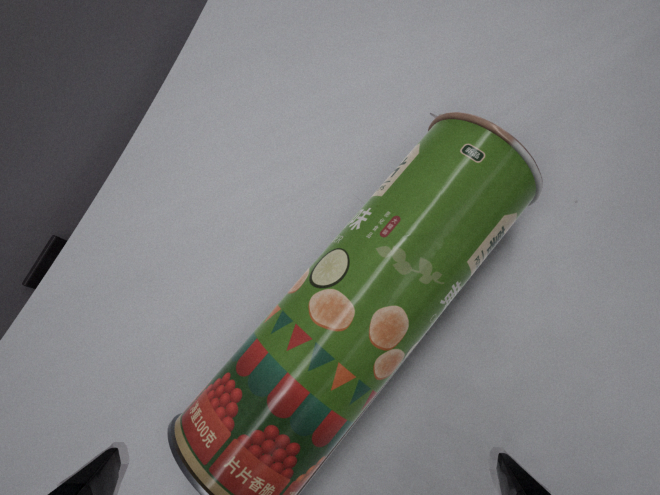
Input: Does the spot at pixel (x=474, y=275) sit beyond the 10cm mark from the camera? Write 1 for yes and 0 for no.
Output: 1
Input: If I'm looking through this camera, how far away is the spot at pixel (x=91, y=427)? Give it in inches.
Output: The camera is 10.0in from the spot at pixel (x=91, y=427).
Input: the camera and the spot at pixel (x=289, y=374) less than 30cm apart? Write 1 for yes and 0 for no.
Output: 1
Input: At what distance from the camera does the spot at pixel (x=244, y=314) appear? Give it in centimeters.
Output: Roughly 25.8cm.
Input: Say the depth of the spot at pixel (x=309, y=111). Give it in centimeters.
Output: About 30.1cm from the camera.
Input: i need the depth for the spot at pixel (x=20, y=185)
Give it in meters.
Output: It's 0.581m away.
